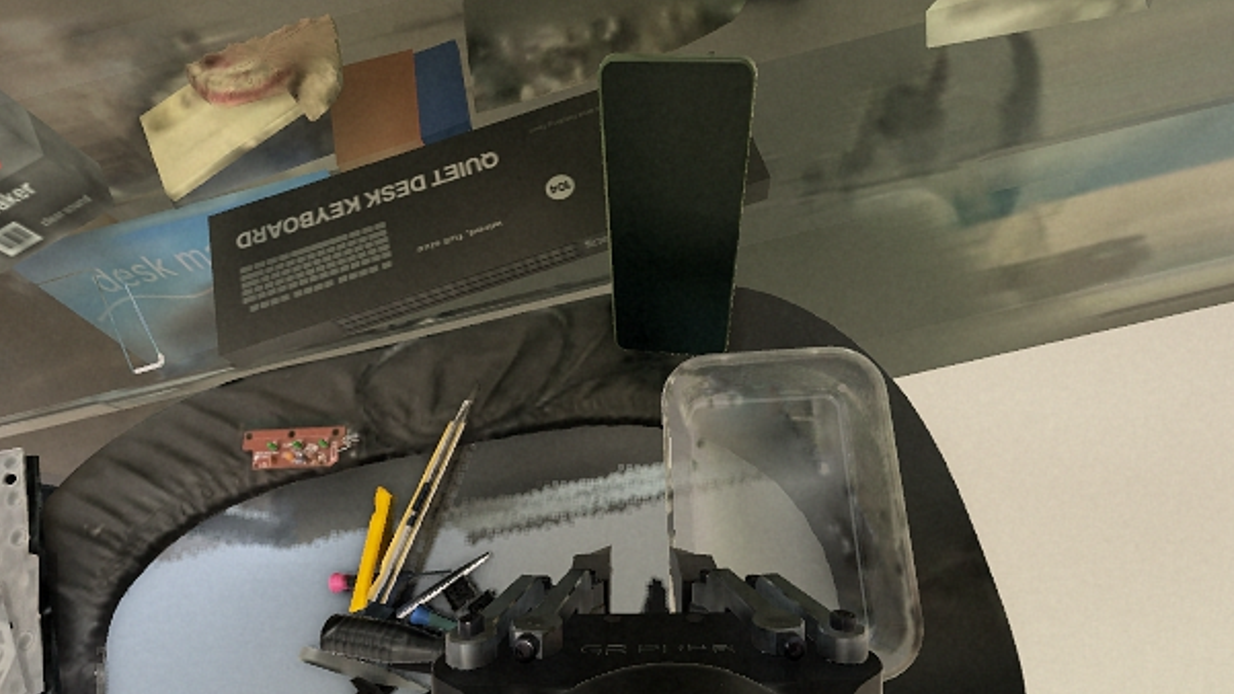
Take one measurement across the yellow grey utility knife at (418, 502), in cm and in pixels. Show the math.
Actual span ≈ 12.2 cm
Edge pixels: (374, 617), (450, 423)
Span in the image = √((450 - 374)² + (617 - 423)²) = 208 px
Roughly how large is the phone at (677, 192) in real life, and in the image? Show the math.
Actual span ≈ 16.0 cm
Edge pixels: (677, 53), (677, 355)
Span in the image = 355 - 53 = 302 px
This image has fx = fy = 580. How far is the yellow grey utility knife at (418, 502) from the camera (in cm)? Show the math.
Depth = focal length × actual span / span in the image = 580 × 12.2 / 208 = 34.0 cm
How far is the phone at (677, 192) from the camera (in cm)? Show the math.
Depth = focal length × actual span / span in the image = 580 × 16.0 / 302 = 30.7 cm
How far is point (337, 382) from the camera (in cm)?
39.0
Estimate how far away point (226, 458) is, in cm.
38.3
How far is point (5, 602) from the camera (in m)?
0.36
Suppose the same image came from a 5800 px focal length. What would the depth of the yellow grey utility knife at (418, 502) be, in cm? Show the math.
Depth = focal length × actual span / span in the image = 5800 × 12.2 / 208 = 340.2 cm
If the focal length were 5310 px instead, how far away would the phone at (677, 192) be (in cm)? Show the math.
Depth = focal length × actual span / span in the image = 5310 × 16.0 / 302 = 281.3 cm
